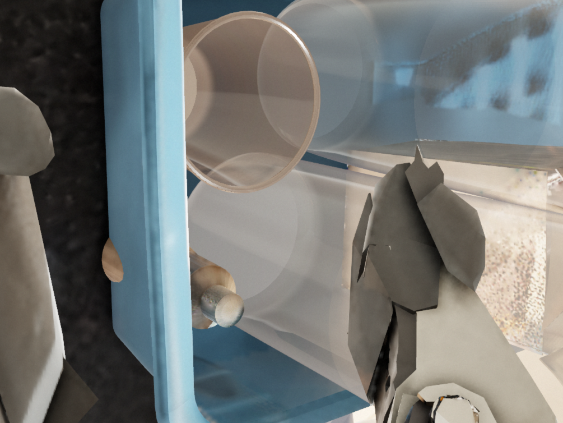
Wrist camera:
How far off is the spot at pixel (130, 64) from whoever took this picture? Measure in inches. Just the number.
8.2
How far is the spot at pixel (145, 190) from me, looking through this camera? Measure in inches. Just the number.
7.0
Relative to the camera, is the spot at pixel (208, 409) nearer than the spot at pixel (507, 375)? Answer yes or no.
no
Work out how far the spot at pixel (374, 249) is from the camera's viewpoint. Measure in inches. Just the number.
4.4
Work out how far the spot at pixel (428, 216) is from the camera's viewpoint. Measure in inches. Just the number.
4.4
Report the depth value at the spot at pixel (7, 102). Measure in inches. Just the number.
3.9
